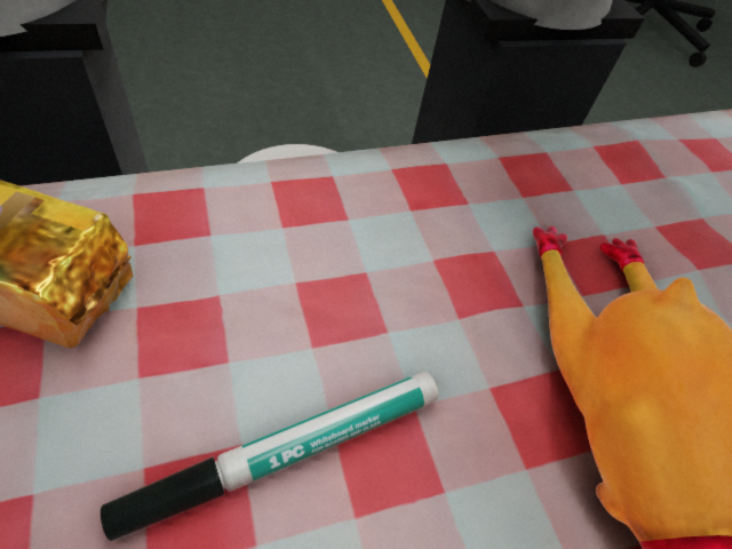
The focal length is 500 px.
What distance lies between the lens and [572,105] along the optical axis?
55.8 cm

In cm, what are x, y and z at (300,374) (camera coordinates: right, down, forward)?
(-3.2, 4.9, 24.6)

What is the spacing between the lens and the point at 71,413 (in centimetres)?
21.9

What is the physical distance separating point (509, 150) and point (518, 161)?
0.014 meters

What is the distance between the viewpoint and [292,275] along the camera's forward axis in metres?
0.278

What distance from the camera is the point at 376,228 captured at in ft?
1.008

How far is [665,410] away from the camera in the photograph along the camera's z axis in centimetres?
19.5

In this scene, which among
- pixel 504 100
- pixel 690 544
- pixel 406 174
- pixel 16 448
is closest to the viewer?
pixel 690 544

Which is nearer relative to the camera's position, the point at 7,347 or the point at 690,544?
the point at 690,544

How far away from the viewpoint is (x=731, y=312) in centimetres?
30.1

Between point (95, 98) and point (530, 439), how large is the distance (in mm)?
413

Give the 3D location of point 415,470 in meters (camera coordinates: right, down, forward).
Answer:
(0.022, 0.088, 0.225)

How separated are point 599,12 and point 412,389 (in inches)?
17.37

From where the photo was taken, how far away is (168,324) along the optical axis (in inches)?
9.91

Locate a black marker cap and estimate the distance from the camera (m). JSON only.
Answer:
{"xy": [150, 509], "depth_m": 0.192}

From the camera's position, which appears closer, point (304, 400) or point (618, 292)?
point (304, 400)

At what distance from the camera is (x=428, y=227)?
31.2 cm

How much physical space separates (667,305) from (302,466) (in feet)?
0.567
